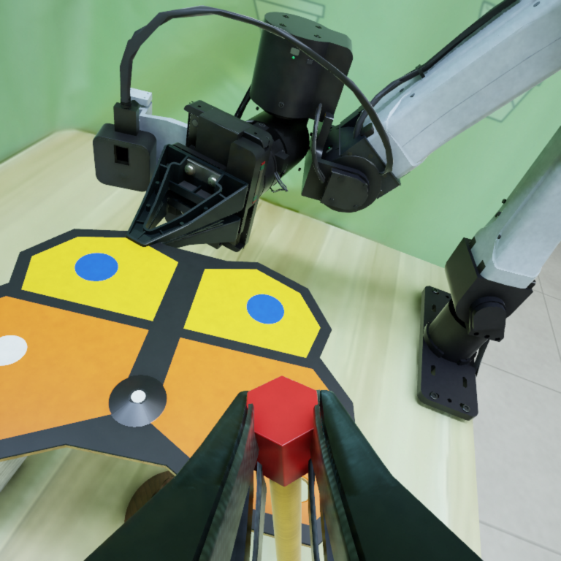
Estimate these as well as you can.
Let me know the depth of the pin @ column 283, row 417.
1: 0.167 metres
2: 0.084 metres
3: 0.332 metres
Answer: 2
Along the viewing direction, how far away is pixel column 37, row 539?
1: 1.022 metres
2: 0.571 metres
3: 0.319 metres
4: 0.178 metres
Answer: 3
I wonder if pixel column 395, row 370 is further away from the camera than pixel column 521, row 395.
1: No
2: Yes
Answer: 1
How far off is the pin @ column 283, row 417 from pixel column 395, row 370?
1: 0.927 metres
2: 1.859 metres
3: 0.462 metres
Answer: 3
